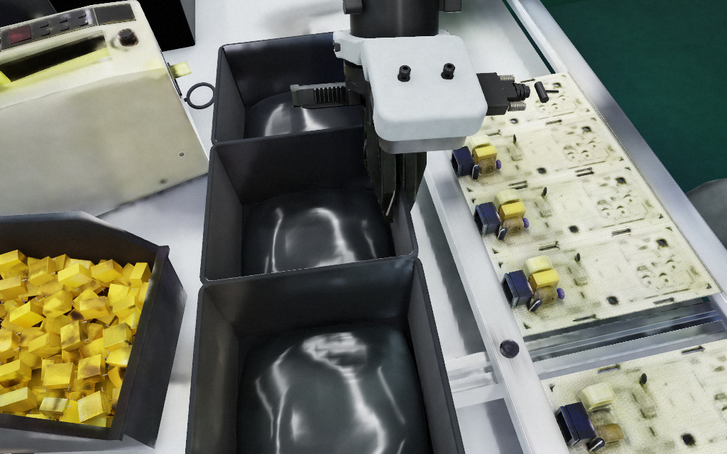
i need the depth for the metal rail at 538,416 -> 32.5 cm
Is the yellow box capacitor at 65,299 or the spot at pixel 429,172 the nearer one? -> The yellow box capacitor at 65,299
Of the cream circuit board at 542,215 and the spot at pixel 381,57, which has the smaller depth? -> The spot at pixel 381,57
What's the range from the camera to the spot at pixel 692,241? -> 39.0 cm
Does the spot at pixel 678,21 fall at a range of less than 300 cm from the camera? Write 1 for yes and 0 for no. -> 1
